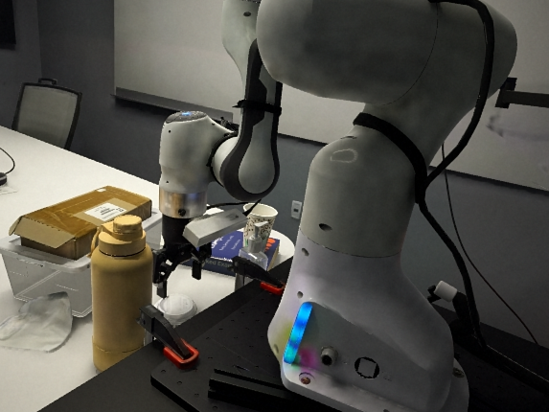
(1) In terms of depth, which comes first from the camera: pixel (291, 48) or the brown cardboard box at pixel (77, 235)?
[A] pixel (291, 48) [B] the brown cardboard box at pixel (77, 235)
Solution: [A]
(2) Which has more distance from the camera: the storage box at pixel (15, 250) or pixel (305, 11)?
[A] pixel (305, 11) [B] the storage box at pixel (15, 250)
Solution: [B]
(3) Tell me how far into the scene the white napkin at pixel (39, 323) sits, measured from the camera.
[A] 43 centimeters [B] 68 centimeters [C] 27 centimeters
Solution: [B]
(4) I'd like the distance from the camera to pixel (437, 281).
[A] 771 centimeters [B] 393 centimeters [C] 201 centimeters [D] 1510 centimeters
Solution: [C]
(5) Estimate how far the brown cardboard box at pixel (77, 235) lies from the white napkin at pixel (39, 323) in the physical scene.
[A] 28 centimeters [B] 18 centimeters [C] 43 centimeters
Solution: [B]
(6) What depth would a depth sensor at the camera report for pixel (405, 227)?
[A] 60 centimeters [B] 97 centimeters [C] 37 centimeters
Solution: [C]
